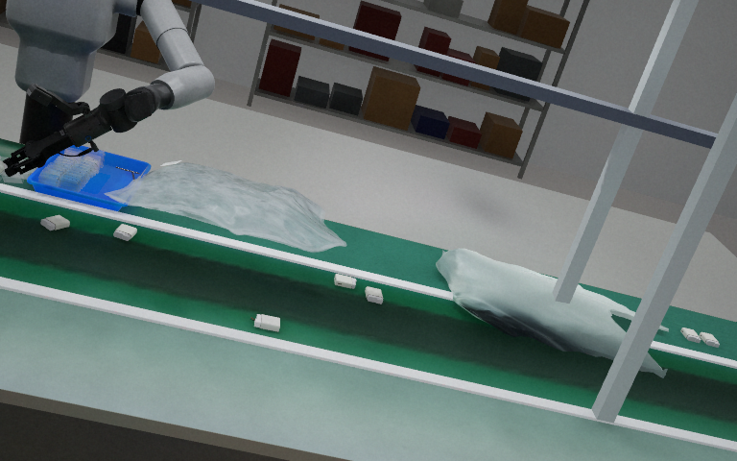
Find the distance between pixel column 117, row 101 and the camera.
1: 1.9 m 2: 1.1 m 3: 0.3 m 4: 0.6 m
1: 1.9 m
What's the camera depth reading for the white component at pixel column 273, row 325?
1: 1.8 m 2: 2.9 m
1: 1.8 m
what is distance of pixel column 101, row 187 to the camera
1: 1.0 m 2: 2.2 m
2: 2.2 m
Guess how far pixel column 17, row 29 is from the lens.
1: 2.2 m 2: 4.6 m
1: 2.2 m
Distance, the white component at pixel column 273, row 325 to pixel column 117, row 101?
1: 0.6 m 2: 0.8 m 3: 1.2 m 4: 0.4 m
1: 0.6 m
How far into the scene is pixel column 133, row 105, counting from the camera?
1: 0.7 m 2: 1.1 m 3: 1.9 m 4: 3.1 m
3: 1.9 m
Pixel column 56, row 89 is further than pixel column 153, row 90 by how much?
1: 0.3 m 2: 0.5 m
1: 0.3 m
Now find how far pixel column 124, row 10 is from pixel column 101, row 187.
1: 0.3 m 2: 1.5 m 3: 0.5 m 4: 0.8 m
3: 0.5 m
